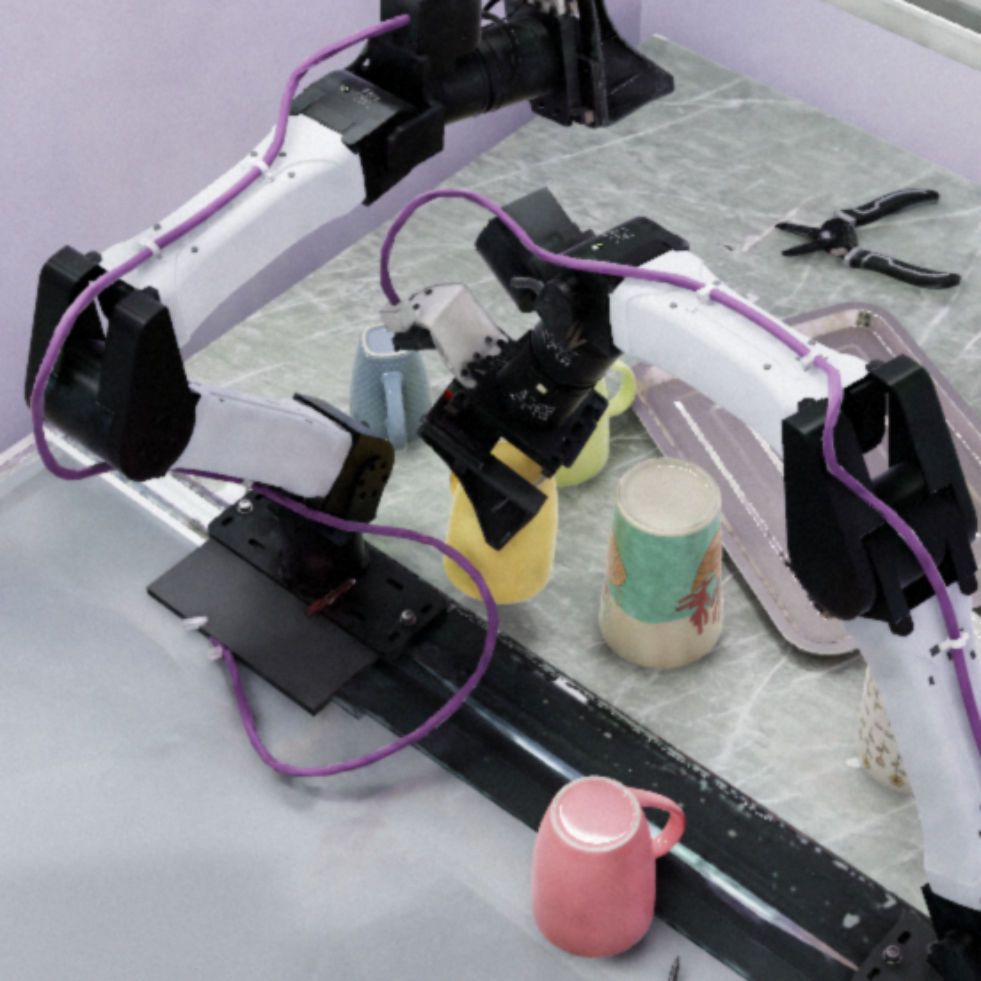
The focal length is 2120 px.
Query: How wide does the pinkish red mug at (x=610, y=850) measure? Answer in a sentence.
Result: The width of the pinkish red mug at (x=610, y=850) is 0.09m.
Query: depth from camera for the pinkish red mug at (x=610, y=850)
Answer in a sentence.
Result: In camera coordinates, the pinkish red mug at (x=610, y=850) has a depth of 1.34m.
